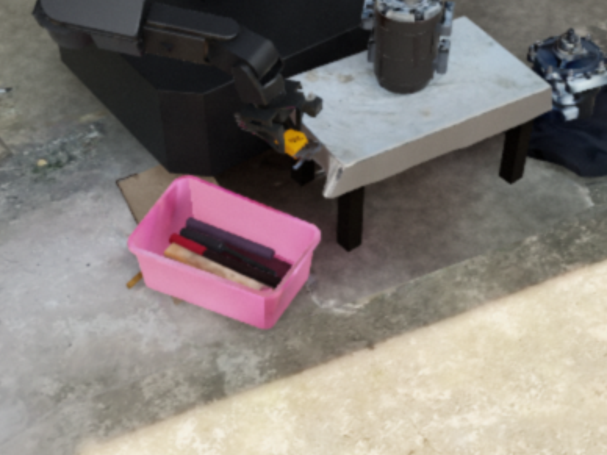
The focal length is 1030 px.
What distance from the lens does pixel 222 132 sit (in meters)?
2.02

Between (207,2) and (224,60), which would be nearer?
(224,60)

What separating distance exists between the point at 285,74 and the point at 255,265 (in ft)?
1.29

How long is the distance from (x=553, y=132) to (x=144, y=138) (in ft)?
2.76

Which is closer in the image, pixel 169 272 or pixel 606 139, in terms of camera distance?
pixel 169 272

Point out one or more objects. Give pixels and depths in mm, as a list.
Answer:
- dark cloth [587,158]: 2095 mm
- pink plastic tool tub [279,227]: 1897 mm
- grey metal compressor [412,49]: 1838 mm

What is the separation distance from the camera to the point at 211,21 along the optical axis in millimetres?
1660

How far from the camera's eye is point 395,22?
1804 mm

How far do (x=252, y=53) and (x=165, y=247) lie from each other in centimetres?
47.3

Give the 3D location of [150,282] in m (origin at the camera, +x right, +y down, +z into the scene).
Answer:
(-0.280, 0.100, 1.882)

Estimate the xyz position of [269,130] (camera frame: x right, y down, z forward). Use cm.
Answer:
(-5.6, -16.2, 171.9)

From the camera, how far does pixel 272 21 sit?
2.09 meters

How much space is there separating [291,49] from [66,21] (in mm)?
534

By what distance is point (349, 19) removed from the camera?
2095 millimetres

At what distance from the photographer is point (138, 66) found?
78.34 inches

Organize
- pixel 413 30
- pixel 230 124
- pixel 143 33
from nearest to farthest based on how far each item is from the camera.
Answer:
pixel 143 33, pixel 413 30, pixel 230 124

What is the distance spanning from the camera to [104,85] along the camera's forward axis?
2.18m

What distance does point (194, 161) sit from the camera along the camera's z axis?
6.727 ft
